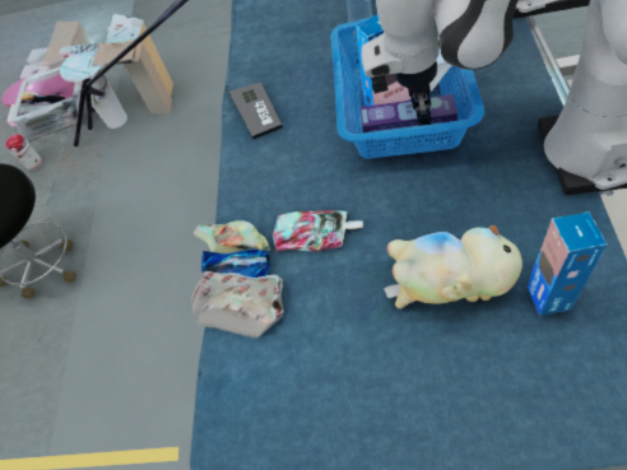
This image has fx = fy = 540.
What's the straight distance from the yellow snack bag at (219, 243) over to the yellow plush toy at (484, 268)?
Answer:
Just about 0.476 metres.
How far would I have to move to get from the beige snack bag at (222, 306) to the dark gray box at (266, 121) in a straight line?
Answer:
Around 0.453 metres.
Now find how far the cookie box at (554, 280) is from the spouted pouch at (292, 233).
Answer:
Approximately 0.448 metres.
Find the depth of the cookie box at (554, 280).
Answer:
The camera is 0.779 metres from the cookie box at (554, 280).
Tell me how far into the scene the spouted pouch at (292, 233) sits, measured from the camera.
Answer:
It's roughly 1.012 metres from the lens.
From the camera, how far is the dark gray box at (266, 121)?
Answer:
It's 1.188 metres away.
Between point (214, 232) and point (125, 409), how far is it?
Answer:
roughly 0.932 metres
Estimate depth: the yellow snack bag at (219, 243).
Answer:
1.023 metres from the camera.
